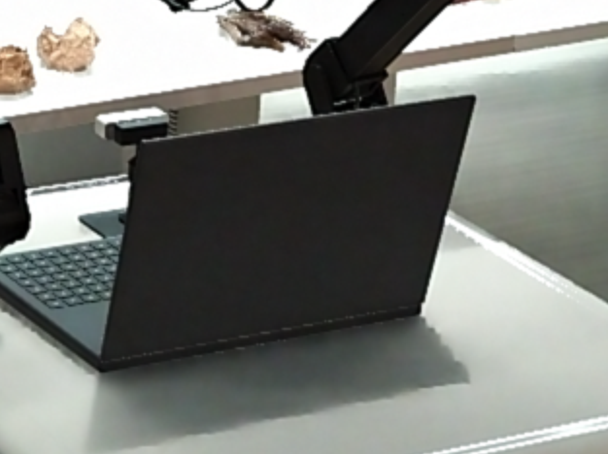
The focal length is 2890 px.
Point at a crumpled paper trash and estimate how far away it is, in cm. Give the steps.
Position in the image: (72, 47)
Edge pixels: (36, 53), (100, 39)
Apparent span = sqrt((100 - 36)**2 + (53 - 39)**2) = 66 px
Actual span ~ 8.0 cm
Depth = focal length * actual span / apparent span = 2890 * 8.0 / 66 = 350.3 cm
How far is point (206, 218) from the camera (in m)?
2.615
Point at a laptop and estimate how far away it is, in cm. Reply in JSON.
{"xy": [377, 200], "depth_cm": 270.8}
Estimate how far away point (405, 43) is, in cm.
313.6
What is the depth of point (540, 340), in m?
2.774
